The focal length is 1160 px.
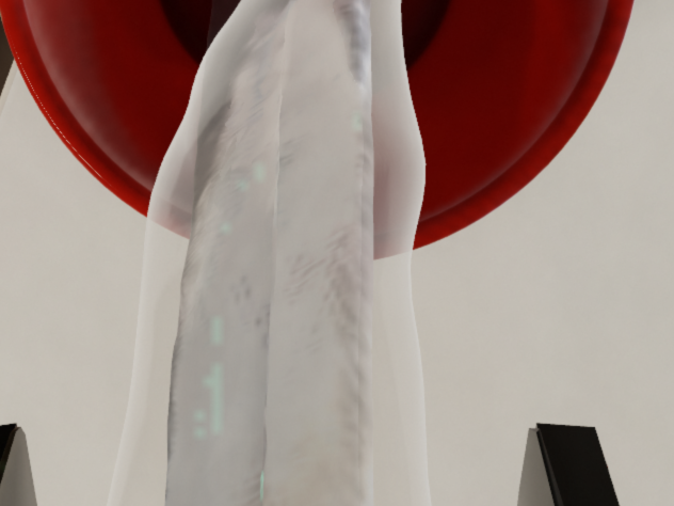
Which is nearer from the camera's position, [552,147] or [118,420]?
[552,147]

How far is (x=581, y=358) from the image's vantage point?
285 mm

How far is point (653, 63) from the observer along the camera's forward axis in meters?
0.27

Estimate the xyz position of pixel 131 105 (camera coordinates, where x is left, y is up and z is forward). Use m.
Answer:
(0.034, 0.024, 0.191)

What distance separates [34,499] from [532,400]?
0.597 ft

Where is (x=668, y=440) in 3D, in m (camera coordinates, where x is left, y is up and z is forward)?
(-0.082, -0.046, 0.290)

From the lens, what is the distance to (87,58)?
182 mm

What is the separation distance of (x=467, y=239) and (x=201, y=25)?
80 mm

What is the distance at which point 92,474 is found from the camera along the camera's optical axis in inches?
11.41

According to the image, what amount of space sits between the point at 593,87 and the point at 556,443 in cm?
6.2

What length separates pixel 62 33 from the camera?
17.3 centimetres

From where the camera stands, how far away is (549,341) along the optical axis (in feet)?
0.93

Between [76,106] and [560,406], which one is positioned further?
[560,406]

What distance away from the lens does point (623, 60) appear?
269mm

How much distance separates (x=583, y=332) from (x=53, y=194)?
13.1 cm

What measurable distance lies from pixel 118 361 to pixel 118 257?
0.085 feet

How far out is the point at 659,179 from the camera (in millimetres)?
275

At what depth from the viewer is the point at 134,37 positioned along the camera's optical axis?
21.8cm

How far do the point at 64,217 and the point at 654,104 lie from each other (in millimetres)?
141

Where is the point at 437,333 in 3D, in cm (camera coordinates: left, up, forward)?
(-2.4, -1.9, 28.3)
